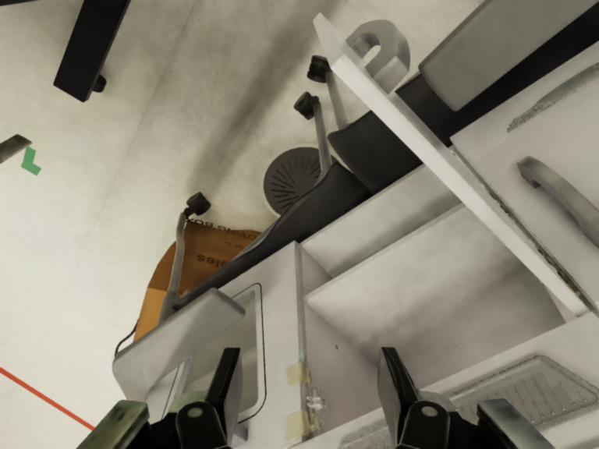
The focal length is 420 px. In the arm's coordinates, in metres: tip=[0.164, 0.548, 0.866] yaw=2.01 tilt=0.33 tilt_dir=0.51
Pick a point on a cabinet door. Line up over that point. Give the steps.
Cabinet door: at (381, 78)
Going straight down, the gripper lands at: (291, 35)
Gap right in the image ≈ 0.043 m
Gap up in the image ≈ 0.091 m, ignoring height (the point only appears below the landing spot because of the viewpoint)
Image right, in the arm's axes = (cos(yaw), sin(yaw)) = (cos(2.01), sin(2.01)) = (-0.425, 0.905)
Image up, in the arm's axes = (-sin(yaw), cos(yaw)) = (-0.905, -0.425)
Move = gap right × image right + gap up × image up = 0.043 × (-0.425, 0.905) + 0.091 × (-0.905, -0.425) = (-0.101, 0.000) m
Goal = tip + move = (0.164, 0.548) + (-0.101, 0.000) = (0.063, 0.548) m
Distance to move = √((-0.101)² + 0.000²) = 0.101 m
Lined up already (within 0.02 m)? 0.101 ≥ 0.02, so no
